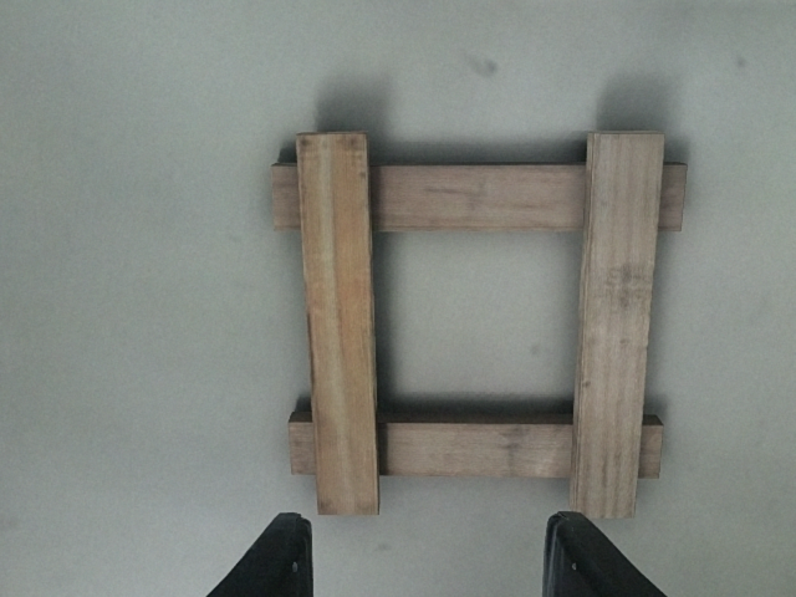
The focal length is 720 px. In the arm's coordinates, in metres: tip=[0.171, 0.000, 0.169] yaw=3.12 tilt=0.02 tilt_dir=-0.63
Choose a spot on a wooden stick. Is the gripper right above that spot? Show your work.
Wooden stick: at (447, 444)
Where the gripper would land: (424, 360)
Gap right in the picture ≈ 0.007 m
Gap up in the picture ≈ -0.024 m
Picture right, in the arm's axes = (cos(yaw), sin(yaw)) = (cos(3.12), sin(3.12)) = (-1.000, 0.022)
Picture up, in the arm's axes = (-sin(yaw), cos(yaw)) = (-0.022, -1.000)
Move = gap right × picture right + gap up × picture up = 0.007 × (-1.000, 0.022) + (-0.024) × (-0.022, -1.000) = (-0.006, 0.024) m
Goal = tip + move = (0.171, 0.000) + (-0.006, 0.024) = (0.165, 0.024) m
Length of the move = √((-0.006)² + 0.024²) = 0.025 m
Lined up (within 0.02 m)? 0.025 ≥ 0.02, so no
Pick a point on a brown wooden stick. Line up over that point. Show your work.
Brown wooden stick: at (332, 228)
Where the gripper would land: (424, 360)
Gap right in the picture ≈ -0.024 m
Gap up in the picture ≈ 0.042 m
Picture right, in the arm's axes = (cos(yaw), sin(yaw)) = (cos(3.12), sin(3.12)) = (-1.000, 0.022)
Picture up, in the arm's axes = (-sin(yaw), cos(yaw)) = (-0.022, -1.000)
Move = gap right × picture right + gap up × picture up = -0.024 × (-1.000, 0.022) + 0.042 × (-0.022, -1.000) = (0.023, -0.043) m
Goal = tip + move = (0.171, 0.000) + (0.023, -0.043) = (0.194, -0.043) m
Length of the move = √(0.023² + (-0.043)²) = 0.049 m
Lined up to begin with (within 0.02 m)? 0.049 ≥ 0.02, so no
